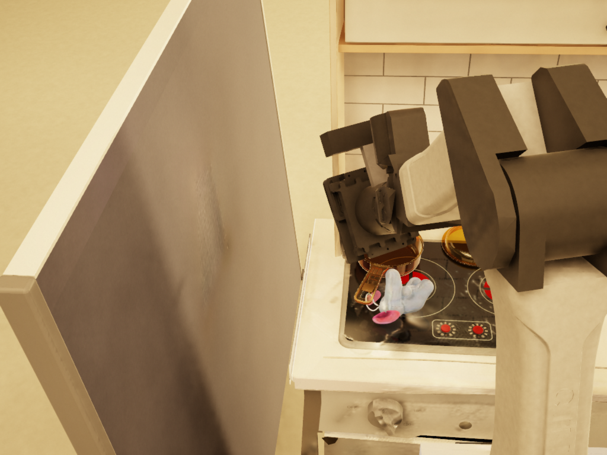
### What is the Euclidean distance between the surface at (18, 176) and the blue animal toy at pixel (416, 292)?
Roughly 183.2 cm.

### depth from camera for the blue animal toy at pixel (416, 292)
Depth: 85.2 cm.

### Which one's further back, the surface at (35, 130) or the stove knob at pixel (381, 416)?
That's the surface at (35, 130).

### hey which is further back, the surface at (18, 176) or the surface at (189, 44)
The surface at (18, 176) lies farther out.

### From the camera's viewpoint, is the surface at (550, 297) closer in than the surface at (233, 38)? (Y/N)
Y

